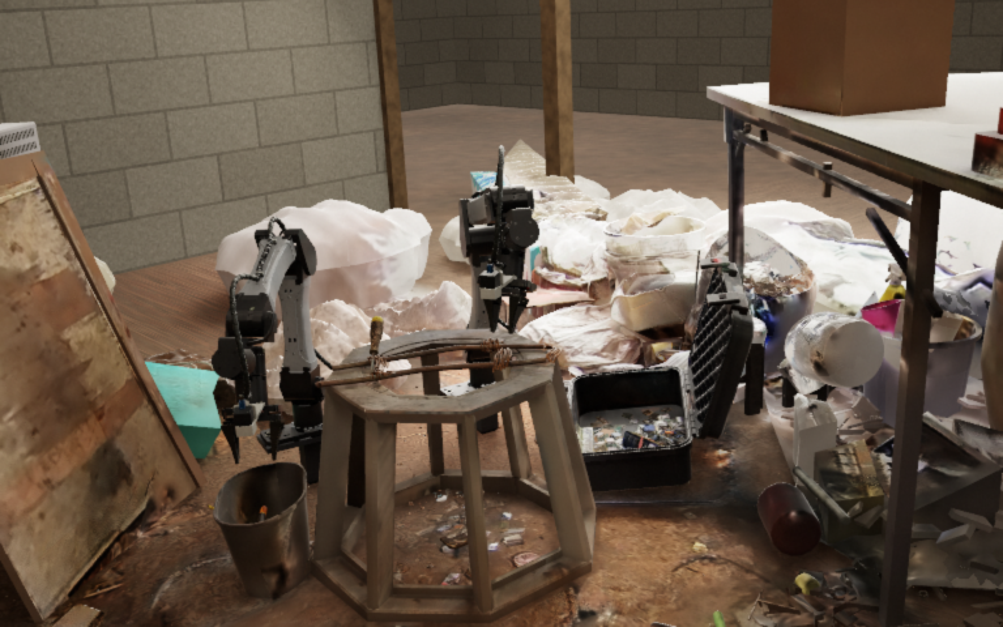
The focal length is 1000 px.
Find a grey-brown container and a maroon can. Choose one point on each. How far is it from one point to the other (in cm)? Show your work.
Grey-brown container: pixel (270, 549), depth ≈ 172.8 cm
Maroon can: pixel (779, 500), depth ≈ 178.1 cm
Difference across the image ≈ 89.8 cm
Depth difference = 178.1 - 172.8 = 5.3 cm
Distance = √(difference across the image² + depth difference²) = √(89.8² + 5.3²) = 90.0 cm
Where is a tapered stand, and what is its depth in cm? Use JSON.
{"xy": [375, 499], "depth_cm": 163.4}
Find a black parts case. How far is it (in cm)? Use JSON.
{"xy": [589, 392], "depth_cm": 232.3}
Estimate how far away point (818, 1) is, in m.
1.763
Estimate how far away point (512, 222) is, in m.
1.794
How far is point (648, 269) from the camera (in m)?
2.704
